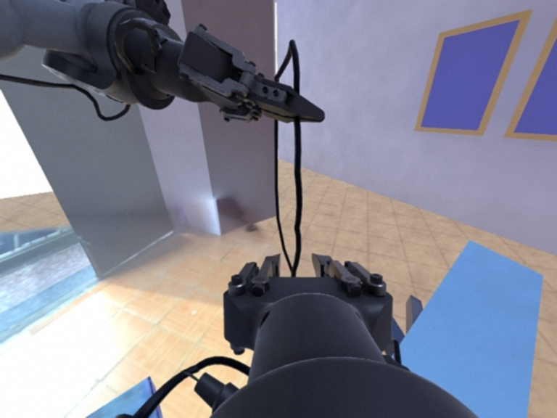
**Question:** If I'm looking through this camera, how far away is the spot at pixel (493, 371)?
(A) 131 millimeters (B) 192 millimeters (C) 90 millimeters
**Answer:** (B) 192 millimeters

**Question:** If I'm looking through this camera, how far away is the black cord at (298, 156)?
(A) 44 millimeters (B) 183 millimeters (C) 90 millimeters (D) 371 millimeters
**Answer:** (B) 183 millimeters

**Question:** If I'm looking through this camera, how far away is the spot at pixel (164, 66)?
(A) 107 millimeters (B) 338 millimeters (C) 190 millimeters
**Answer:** (C) 190 millimeters

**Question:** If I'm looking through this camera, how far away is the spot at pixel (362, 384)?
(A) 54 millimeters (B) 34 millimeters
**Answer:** (B) 34 millimeters

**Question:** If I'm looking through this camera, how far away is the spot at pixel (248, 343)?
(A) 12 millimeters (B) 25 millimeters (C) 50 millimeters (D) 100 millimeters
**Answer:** (D) 100 millimeters

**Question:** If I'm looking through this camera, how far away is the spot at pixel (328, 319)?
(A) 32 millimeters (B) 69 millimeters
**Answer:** (B) 69 millimeters

